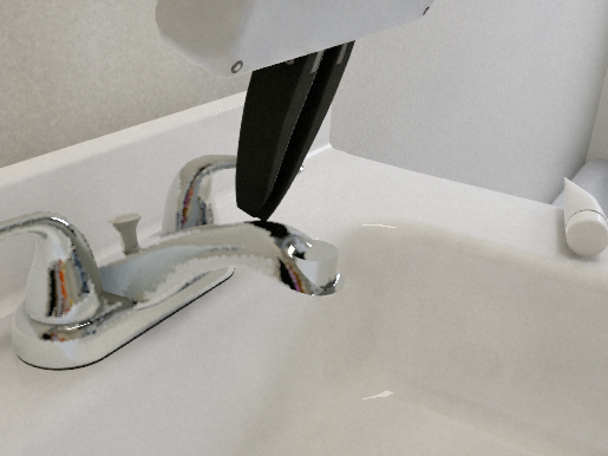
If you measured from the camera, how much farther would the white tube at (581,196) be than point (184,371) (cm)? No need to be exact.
15 centimetres
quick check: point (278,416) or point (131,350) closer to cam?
point (131,350)
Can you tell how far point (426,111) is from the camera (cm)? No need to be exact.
99 centimetres
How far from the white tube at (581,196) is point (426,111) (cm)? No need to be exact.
45 centimetres
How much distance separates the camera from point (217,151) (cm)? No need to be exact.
55 centimetres
